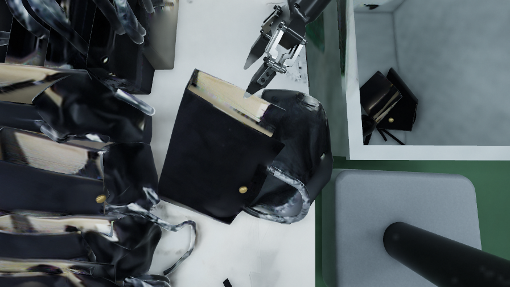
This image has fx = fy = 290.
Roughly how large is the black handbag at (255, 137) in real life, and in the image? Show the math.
True size ≈ 25.6 cm
Opposite edges: (234, 219), (269, 88)
Size in the image = sqrt((269 - 234)^2 + (219 - 88)^2) = 136 px
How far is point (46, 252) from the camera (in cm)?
43.8
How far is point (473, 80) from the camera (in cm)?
92.3
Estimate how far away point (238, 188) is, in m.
0.49
